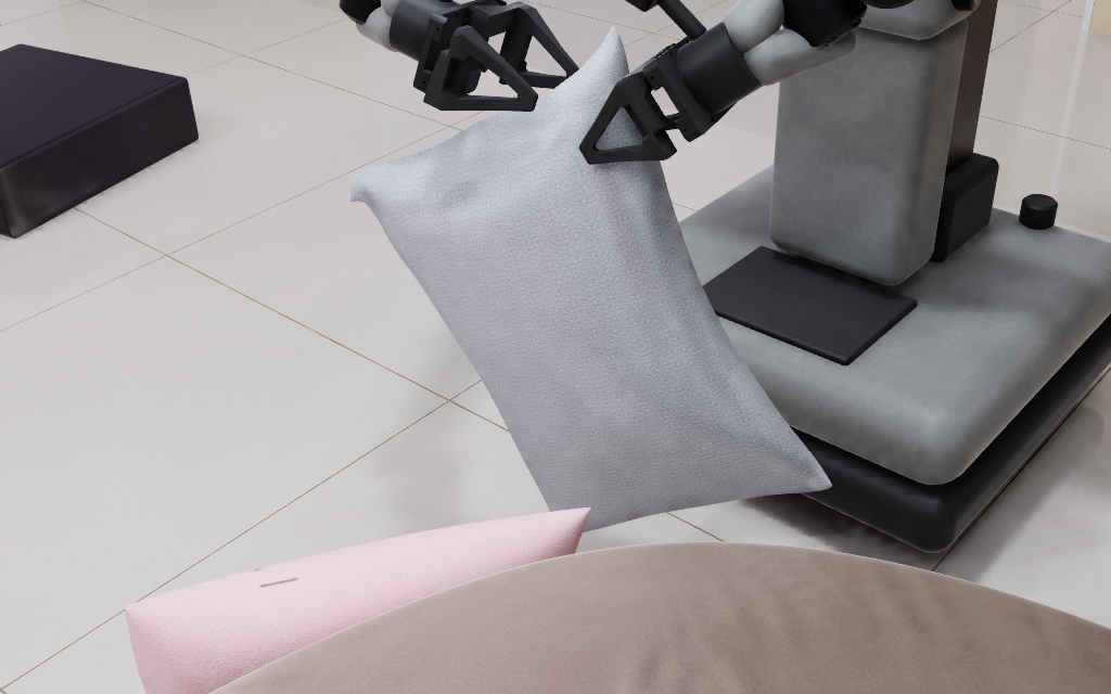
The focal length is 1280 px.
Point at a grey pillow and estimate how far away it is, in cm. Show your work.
Pixel: (652, 367)
Edge pixels: (485, 118), (670, 511)
Span in pixels = √((670 − 485)² + (511 − 118)²) = 434 px
True span ≈ 39.2 cm
Depth = focal length × true span / span in pixels = 1280 × 39.2 / 434 = 115.6 cm
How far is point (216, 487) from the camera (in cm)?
145.4
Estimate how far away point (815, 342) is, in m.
1.295
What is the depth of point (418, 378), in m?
1.623
